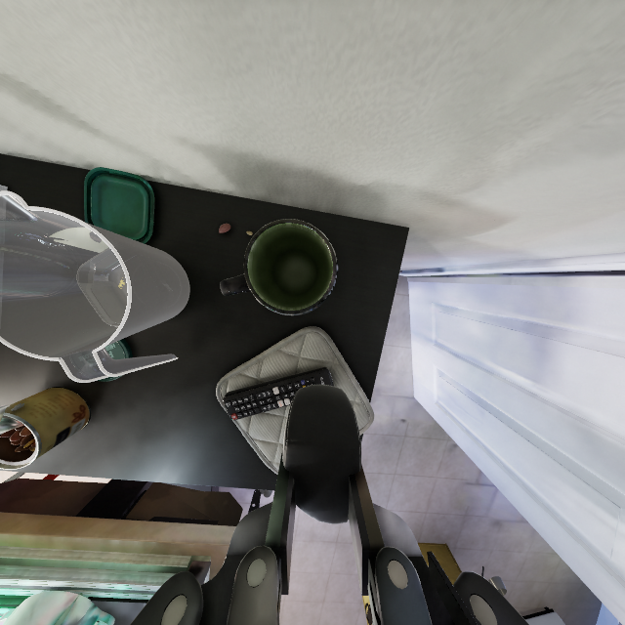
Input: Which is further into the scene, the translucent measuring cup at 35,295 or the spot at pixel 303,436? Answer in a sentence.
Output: My answer is the translucent measuring cup at 35,295.
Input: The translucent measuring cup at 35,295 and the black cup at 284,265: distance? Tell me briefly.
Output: Somewhere around 26.3 cm.
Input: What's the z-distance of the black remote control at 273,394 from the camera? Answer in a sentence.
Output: The black remote control at 273,394 sits about 27.5 cm away.
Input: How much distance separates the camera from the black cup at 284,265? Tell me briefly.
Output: Looks like 27.2 cm.
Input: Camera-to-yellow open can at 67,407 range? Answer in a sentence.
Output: It's roughly 28.1 cm from the lens.
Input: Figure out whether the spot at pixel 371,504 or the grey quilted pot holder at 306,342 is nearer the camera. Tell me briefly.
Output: Looks like the spot at pixel 371,504.
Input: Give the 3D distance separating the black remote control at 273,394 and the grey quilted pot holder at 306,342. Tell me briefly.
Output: 9.0 cm
